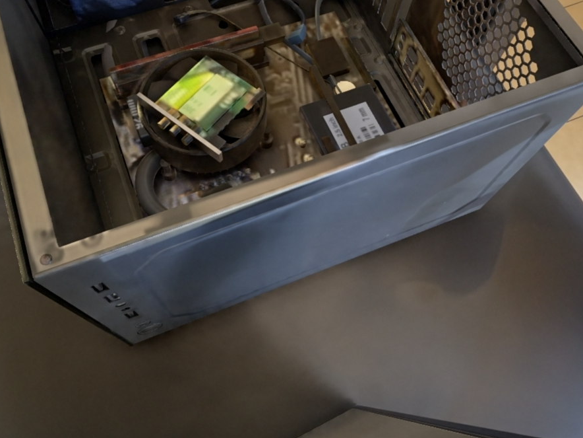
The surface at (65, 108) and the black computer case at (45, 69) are 0.042 metres apart.
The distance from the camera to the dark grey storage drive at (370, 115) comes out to 0.452 metres.
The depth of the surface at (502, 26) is 0.341 metres.
